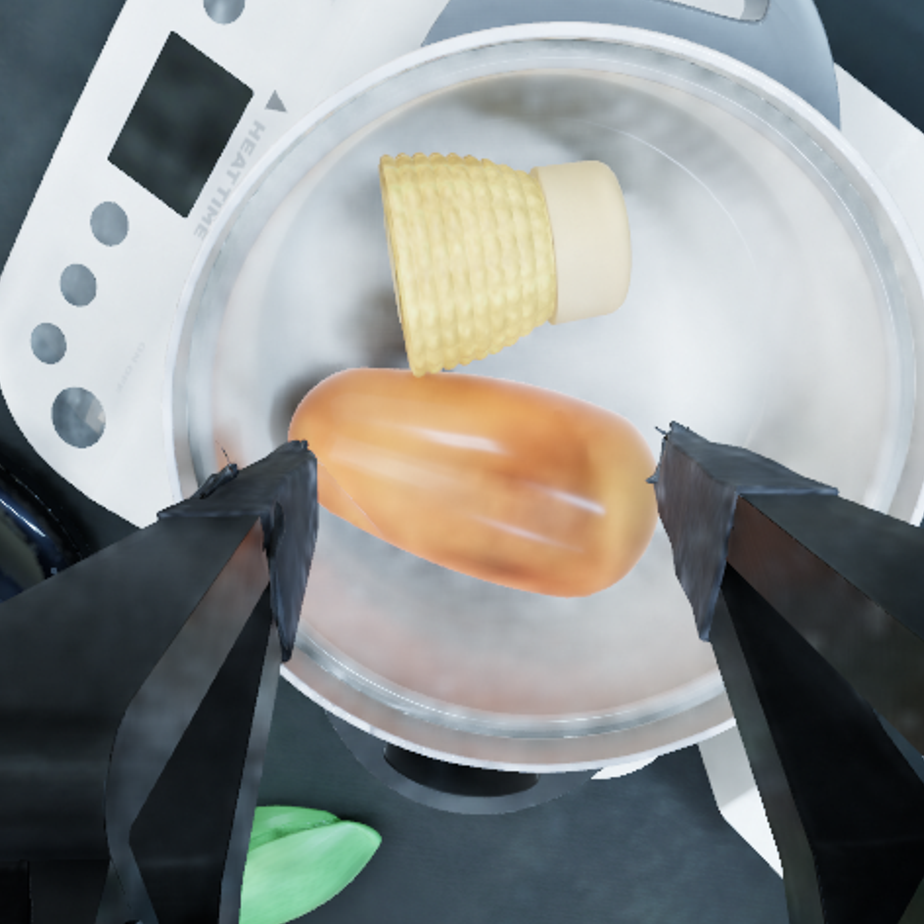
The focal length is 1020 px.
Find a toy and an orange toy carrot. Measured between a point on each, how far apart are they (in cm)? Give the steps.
Toy: at (517, 277), depth: about 16.2 cm
Orange toy carrot: at (537, 513), depth: about 17.1 cm
Offset in the image plane: about 3.8 cm
Depth offset = 17.1 - 16.2 = 0.9 cm
Distance = sqrt(offset in the image plane^2 + depth offset^2) = sqrt(3.8^2 + 0.9^2) = 3.9 cm
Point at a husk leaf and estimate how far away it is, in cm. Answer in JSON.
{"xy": [277, 827], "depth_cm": 28.7}
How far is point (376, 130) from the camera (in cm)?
17.7
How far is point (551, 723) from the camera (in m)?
0.180
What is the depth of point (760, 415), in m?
0.204
